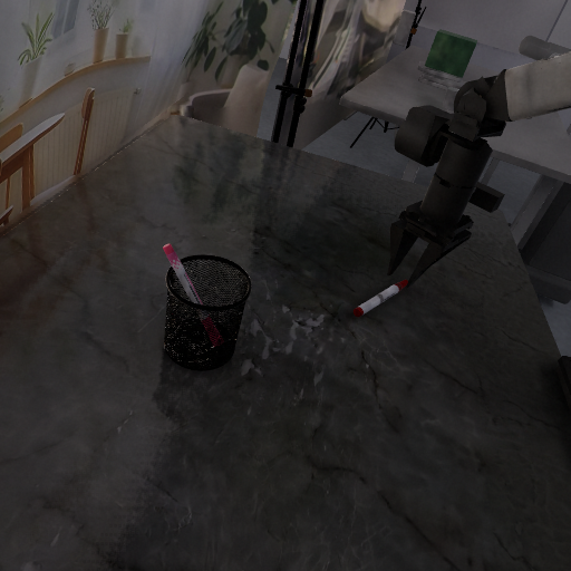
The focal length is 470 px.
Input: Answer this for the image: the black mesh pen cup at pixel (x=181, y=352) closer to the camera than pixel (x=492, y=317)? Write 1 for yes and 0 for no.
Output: 1
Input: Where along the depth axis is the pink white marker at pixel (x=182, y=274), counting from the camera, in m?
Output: 0.495 metres.
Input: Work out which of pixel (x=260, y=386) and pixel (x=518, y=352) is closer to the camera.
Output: Pixel (x=260, y=386).
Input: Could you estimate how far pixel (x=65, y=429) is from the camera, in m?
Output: 0.437 metres.
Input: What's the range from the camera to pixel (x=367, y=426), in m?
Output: 0.517 metres.
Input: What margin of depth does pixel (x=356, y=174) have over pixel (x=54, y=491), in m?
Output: 0.675 metres.
